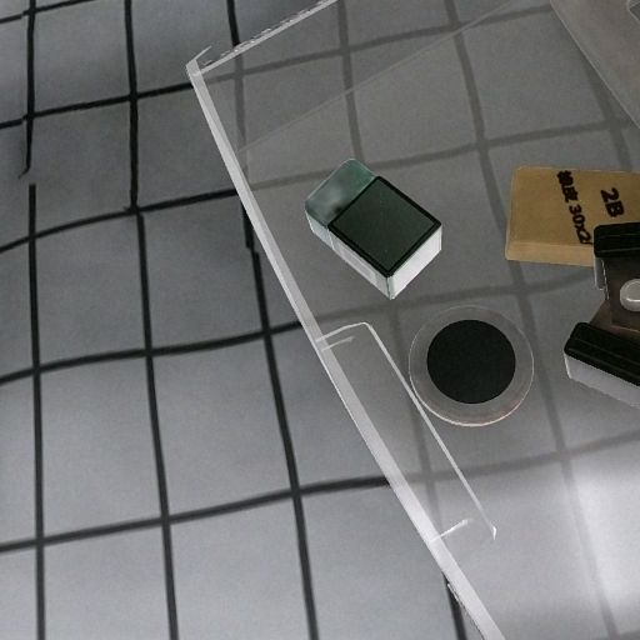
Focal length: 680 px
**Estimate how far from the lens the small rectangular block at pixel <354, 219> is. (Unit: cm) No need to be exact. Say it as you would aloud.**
Seventeen centimetres

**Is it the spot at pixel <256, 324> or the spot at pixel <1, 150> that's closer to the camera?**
The spot at pixel <256, 324>

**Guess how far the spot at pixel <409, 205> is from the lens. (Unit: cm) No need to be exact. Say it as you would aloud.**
Seventeen centimetres

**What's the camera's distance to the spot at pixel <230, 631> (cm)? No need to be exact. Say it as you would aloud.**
Eighteen centimetres

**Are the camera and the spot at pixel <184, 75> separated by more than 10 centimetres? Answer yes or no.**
Yes

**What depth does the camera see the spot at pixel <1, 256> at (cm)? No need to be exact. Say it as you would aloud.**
Twenty-two centimetres

